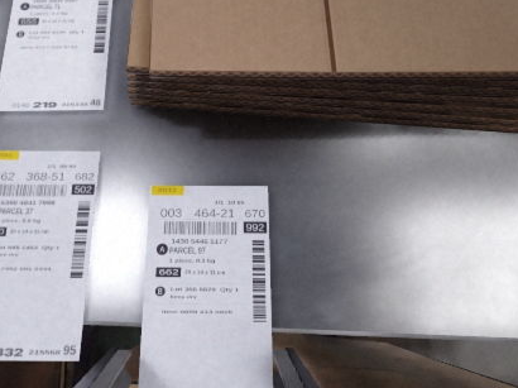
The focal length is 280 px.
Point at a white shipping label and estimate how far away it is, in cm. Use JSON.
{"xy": [49, 36], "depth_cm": 20.8}
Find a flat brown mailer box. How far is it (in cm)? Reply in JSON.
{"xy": [394, 95], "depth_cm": 16.7}
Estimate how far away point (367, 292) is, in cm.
17.1
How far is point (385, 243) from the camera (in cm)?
17.8
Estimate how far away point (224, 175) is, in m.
0.188
